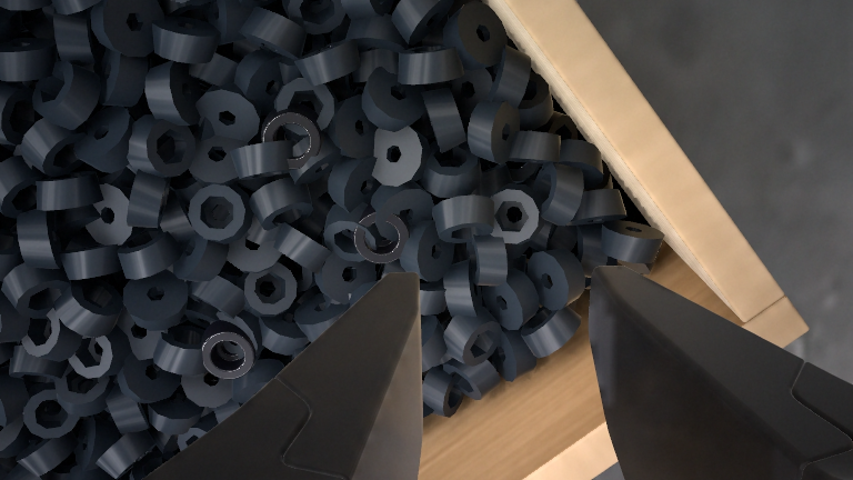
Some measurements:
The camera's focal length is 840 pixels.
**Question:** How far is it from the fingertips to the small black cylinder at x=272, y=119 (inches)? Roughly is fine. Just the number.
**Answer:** 4

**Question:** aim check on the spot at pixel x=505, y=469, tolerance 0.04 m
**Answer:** No.

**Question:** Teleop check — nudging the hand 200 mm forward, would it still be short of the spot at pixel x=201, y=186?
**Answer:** No.

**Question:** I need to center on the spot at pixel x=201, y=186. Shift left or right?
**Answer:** left

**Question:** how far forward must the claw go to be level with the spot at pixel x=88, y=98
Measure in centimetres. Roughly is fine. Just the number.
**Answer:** 9

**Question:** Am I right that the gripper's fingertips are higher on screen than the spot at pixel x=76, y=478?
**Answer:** Yes.

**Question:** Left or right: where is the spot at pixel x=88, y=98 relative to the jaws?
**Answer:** left

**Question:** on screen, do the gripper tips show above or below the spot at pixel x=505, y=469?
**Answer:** Above.

